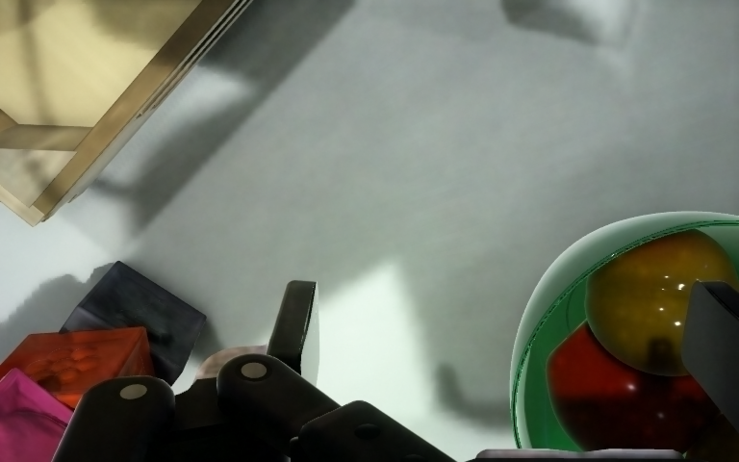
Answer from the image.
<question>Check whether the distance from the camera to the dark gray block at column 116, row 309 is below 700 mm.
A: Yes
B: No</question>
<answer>A</answer>
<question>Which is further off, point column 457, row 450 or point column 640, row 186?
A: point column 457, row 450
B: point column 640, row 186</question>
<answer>A</answer>
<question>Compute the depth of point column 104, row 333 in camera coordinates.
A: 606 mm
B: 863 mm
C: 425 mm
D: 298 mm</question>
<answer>D</answer>
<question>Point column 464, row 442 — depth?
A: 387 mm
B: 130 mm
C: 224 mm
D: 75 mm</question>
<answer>A</answer>
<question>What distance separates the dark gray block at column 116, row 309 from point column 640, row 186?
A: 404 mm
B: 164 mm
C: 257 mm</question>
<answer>C</answer>
